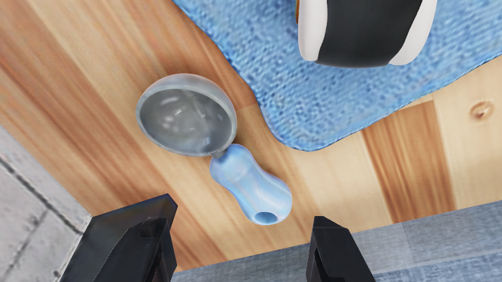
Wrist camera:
the grey scoop side-to-side offset from the jaws = left: 0.015 m
closer_to_gripper pixel <442, 10> vs pixel <202, 146> = pixel <202, 146>
pixel <501, 180> from gripper fingertips = 0.125 m
depth at the grey scoop = 0.159 m
